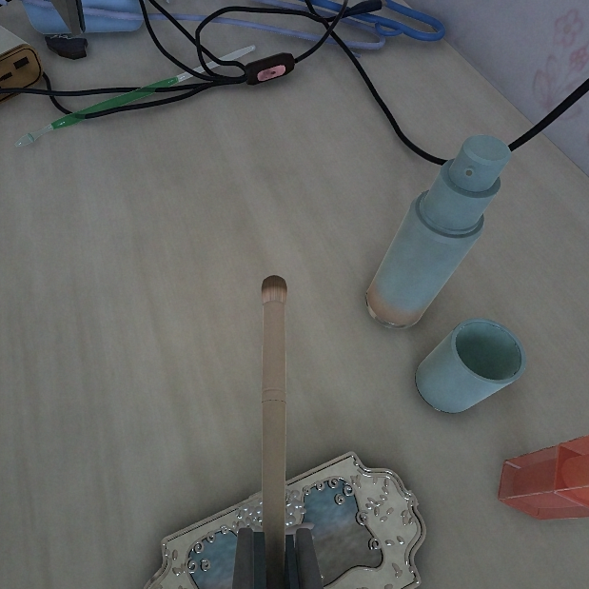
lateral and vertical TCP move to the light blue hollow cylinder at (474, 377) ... right by 90 millimeters and up by 15 millimeters
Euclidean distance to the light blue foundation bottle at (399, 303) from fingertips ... 147 millimeters
